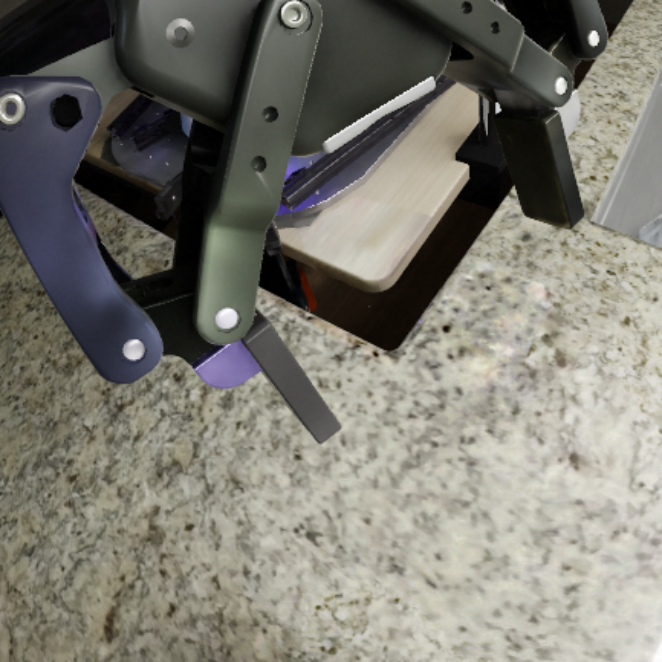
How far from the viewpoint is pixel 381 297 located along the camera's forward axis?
1524mm

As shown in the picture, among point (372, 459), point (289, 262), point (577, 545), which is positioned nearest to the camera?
point (577, 545)

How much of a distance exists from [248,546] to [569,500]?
8.98 inches

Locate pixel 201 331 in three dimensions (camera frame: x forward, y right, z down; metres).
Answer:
(0.105, -0.025, 0.000)

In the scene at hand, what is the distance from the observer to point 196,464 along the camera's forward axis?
424mm

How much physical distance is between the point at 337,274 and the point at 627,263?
0.979ft

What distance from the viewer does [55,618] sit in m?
0.371

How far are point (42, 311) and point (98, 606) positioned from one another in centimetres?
31.5

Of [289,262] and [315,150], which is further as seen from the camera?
[289,262]

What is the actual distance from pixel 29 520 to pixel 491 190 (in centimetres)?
61.3

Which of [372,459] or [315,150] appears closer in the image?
[315,150]

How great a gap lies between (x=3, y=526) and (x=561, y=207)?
50.4 cm

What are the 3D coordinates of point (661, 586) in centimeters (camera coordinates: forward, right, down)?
(29.9, 21.0, 18.3)

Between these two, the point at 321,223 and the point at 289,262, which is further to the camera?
the point at 289,262

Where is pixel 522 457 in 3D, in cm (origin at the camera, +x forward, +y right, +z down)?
(37.4, 13.3, 9.4)

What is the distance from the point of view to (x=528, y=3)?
0.132 m

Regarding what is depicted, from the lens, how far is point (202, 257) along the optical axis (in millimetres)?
100

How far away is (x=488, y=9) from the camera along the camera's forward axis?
0.325 ft

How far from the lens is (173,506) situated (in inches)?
16.05

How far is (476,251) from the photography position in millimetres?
479

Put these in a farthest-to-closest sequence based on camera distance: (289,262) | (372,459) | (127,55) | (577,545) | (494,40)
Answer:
(289,262) → (372,459) → (577,545) → (494,40) → (127,55)

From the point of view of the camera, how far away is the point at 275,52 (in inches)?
3.35

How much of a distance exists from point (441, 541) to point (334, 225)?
0.375 metres
